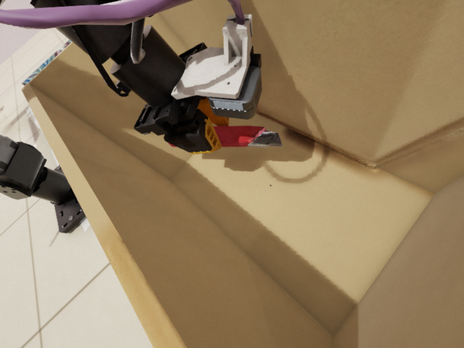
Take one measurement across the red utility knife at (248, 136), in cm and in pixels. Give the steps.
True size ≈ 2.7 cm
Opposite edges: (248, 125), (248, 146)
Size in pixels = 146 − 125 = 21 px
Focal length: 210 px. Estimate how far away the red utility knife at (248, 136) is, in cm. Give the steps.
Depth = focal length × true size / size in pixels = 210 × 2.7 / 21 = 27.0 cm
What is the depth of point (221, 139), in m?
0.282
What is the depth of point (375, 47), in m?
0.147
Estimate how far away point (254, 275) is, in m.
0.218
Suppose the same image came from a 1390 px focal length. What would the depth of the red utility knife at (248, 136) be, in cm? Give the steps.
Depth = focal length × true size / size in pixels = 1390 × 2.7 / 21 = 178.7 cm
